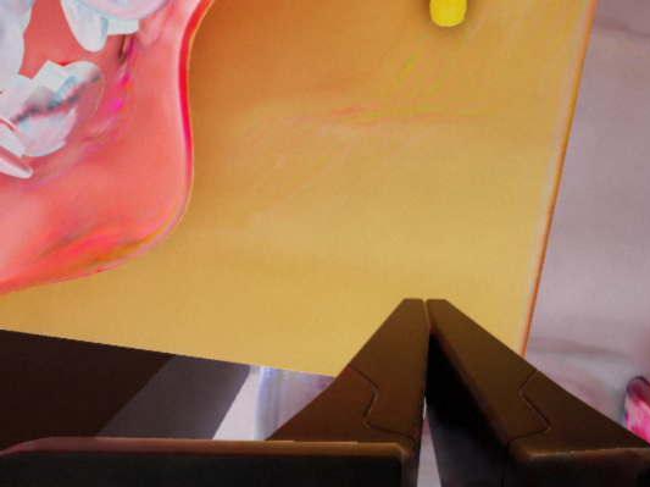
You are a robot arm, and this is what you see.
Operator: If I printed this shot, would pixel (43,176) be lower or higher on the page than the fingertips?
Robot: higher
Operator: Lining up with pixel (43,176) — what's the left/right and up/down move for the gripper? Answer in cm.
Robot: 10.4 cm left, 1.6 cm up
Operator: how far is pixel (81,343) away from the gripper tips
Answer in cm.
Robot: ~39.3 cm
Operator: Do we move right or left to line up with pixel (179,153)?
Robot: left
